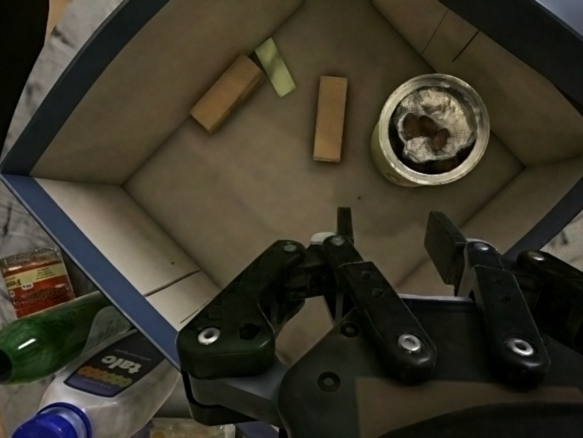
Query: Is the almond @ (411, 130) to the gripper's left or to its right?
Result: right
Query: What is the vertical displacement of the wooden block @ (245, 74) from the gripper axis in the tool frame?
Result: 7.6 centimeters up
Query: left or right of the jaws: the block @ (331, 138)
Result: left
Query: Fingertips to the round container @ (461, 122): how far?
Result: 14.3 centimeters
Query: is the gripper right of the wooden block @ (245, 74)
Answer yes or no.
Result: yes
